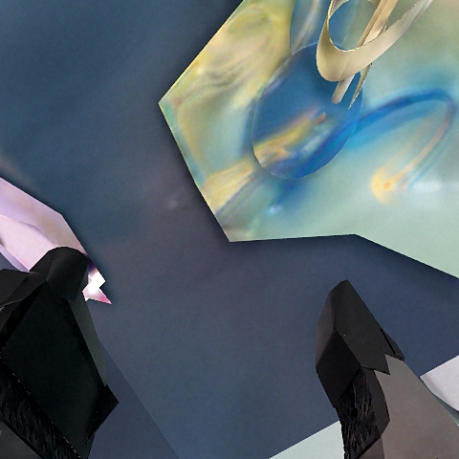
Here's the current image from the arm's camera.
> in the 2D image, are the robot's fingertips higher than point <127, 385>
Yes.
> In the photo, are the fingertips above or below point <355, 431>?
The fingertips appear above point <355, 431> in the photo.
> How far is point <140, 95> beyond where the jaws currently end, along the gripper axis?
0.104 metres forward.
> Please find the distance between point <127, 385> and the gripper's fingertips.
approx 0.105 metres
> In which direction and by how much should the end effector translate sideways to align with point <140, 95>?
It comes to 0.041 metres left.
